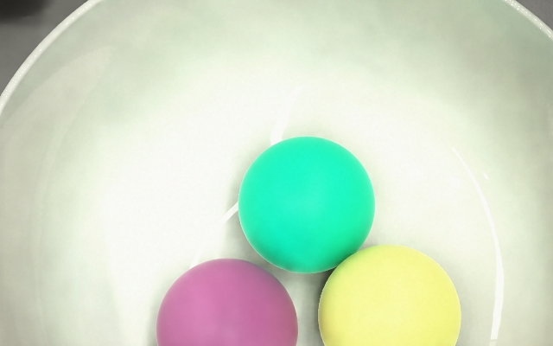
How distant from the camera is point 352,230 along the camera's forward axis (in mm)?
355

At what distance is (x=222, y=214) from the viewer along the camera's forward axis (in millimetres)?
387

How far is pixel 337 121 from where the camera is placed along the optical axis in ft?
1.28

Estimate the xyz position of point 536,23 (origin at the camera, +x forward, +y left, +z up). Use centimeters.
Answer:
(34.3, -7.0, 4.0)

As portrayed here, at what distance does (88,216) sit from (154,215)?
21 mm

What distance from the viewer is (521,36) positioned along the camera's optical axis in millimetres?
349

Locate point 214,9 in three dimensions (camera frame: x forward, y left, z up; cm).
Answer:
(36.7, 1.8, 4.7)

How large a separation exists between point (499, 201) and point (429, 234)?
24mm

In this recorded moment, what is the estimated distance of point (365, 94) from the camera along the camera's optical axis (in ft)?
1.27

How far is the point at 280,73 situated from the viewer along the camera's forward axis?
1.269ft

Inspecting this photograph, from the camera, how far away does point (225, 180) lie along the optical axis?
15.28 inches

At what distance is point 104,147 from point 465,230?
0.11m

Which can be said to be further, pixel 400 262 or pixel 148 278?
pixel 148 278

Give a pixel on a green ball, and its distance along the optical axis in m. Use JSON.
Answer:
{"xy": [324, 183], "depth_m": 0.350}

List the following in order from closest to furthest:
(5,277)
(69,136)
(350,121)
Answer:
(5,277) < (69,136) < (350,121)

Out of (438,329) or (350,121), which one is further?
(350,121)

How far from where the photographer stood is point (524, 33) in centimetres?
34.7

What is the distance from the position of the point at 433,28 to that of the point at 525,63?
1.18 inches
